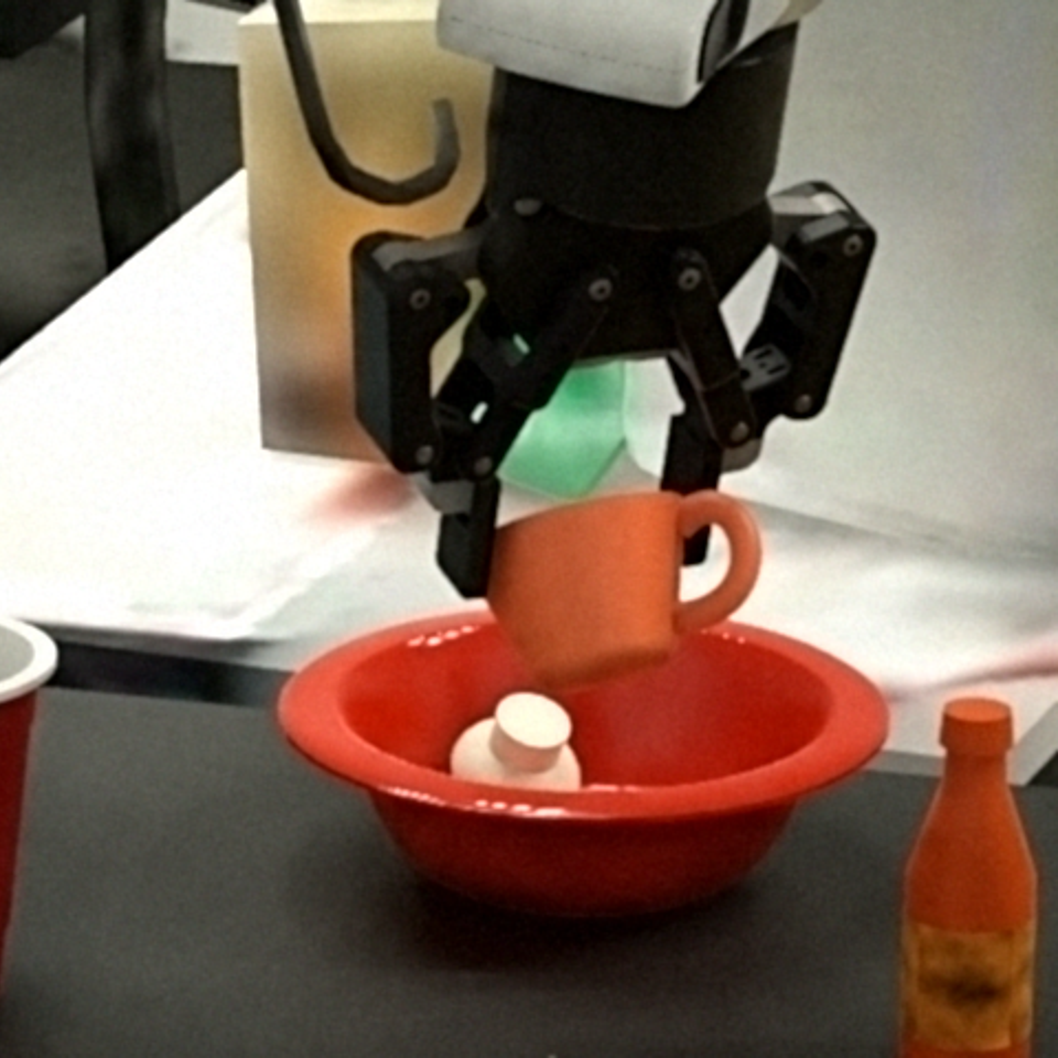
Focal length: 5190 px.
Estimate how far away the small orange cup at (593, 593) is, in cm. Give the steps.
Physical size: about 7.3 cm
Edges: (494, 619), (762, 551)
Size in the image = sqrt((762 - 494)^2 + (619 - 551)^2) = 276 px
Depth = focal length * physical size / size in the image = 5190 * 7.3 / 276 = 137.3 cm
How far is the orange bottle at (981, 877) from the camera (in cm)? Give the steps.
Physical size: about 3.4 cm
Edges: (905, 875), (1035, 880)
Size in the image = sqrt((1035 - 905)^2 + (880 - 875)^2) = 130 px
Depth = focal length * physical size / size in the image = 5190 * 3.4 / 130 = 135.7 cm
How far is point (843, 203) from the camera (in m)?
1.36
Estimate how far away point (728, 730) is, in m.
1.55
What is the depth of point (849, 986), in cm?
143.5
